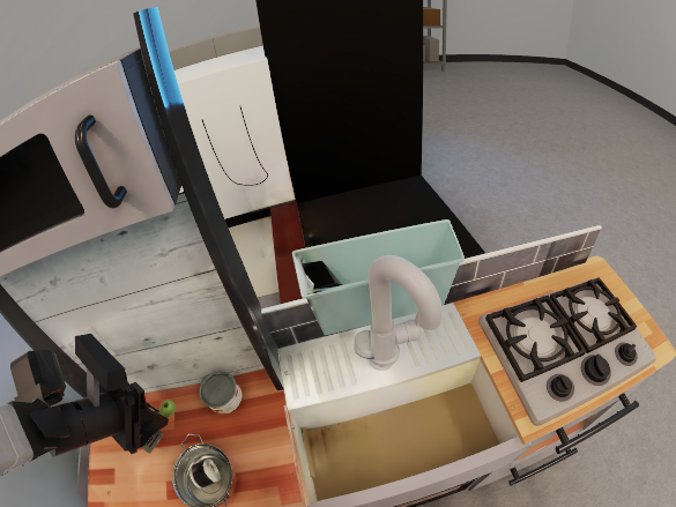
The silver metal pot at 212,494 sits 41.2 centimetres from the camera.
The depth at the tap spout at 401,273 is 36.3 centimetres.
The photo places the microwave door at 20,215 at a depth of 24.8 centimetres.
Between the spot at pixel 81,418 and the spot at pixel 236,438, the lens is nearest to the spot at pixel 81,418.
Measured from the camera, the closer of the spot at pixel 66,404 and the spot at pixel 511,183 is the spot at pixel 66,404.
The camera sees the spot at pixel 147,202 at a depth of 27.9 centimetres.
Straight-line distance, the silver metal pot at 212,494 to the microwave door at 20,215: 43.0 centimetres.
